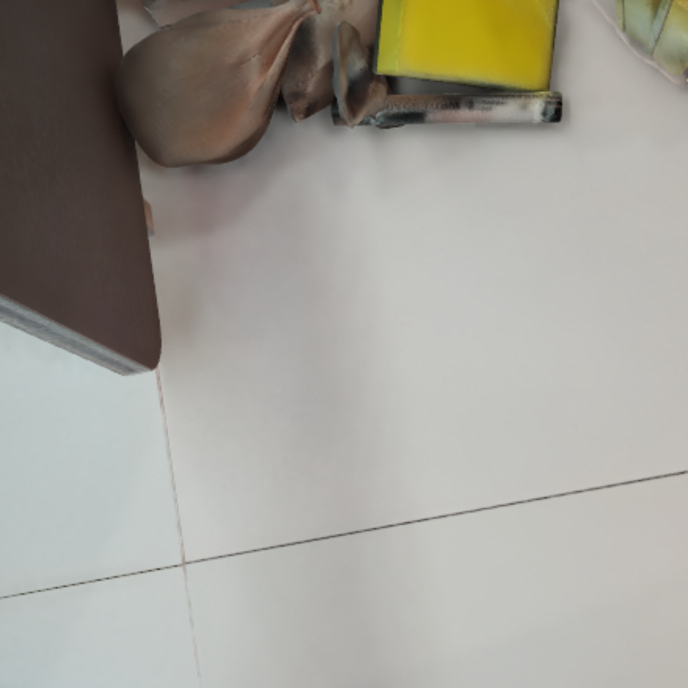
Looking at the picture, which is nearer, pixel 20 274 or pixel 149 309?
pixel 20 274

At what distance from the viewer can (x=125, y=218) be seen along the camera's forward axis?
56.6 centimetres

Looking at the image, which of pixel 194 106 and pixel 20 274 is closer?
pixel 20 274

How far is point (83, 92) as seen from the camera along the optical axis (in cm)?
53.2

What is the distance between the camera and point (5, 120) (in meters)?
0.419

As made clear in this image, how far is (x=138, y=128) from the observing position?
57.5 cm

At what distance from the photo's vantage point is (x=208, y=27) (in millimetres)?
556

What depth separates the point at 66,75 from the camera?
509mm

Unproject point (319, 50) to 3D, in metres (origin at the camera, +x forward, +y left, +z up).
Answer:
(0.580, 0.014, 0.162)

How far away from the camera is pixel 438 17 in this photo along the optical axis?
561 millimetres

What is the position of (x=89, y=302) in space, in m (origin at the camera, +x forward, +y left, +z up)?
(0.480, 0.115, 0.019)

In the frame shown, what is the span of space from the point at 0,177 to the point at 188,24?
19.9 centimetres

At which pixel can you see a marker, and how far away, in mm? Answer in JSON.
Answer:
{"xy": [426, 109], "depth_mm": 605}

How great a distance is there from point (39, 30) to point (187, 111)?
0.332 ft

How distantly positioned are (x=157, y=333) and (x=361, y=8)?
21.1 centimetres

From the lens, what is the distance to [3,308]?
0.398 metres

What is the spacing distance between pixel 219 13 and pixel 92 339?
203mm

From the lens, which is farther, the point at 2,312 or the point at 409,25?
the point at 409,25
